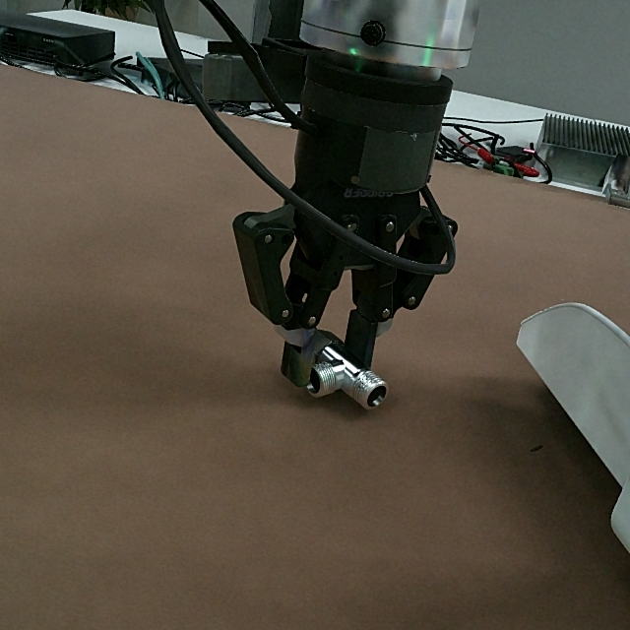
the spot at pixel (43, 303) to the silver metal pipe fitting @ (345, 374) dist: 209 mm
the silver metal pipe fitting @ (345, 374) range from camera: 510 mm
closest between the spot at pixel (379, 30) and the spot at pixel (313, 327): the spot at pixel (379, 30)
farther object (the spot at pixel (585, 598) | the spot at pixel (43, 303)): the spot at pixel (43, 303)
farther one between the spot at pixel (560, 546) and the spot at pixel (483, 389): the spot at pixel (483, 389)
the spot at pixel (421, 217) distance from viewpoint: 508 mm
